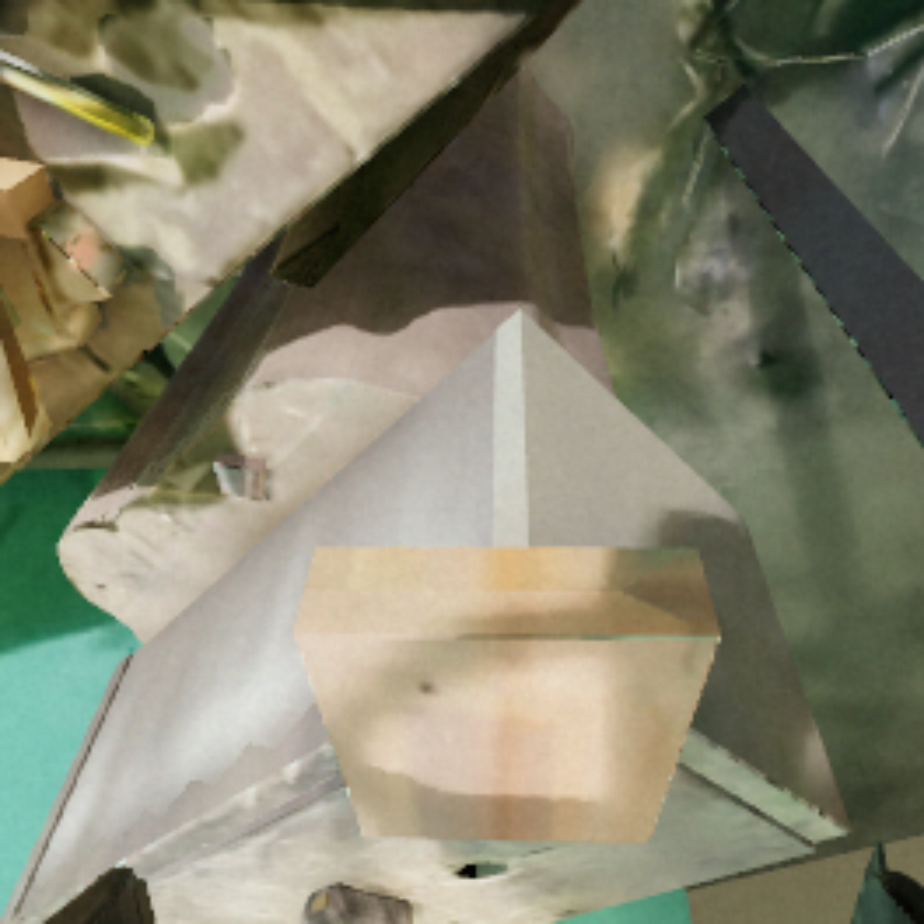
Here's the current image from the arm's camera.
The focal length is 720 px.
the pale wooden block near [530, 652] aperture needed - 7.2 centimeters
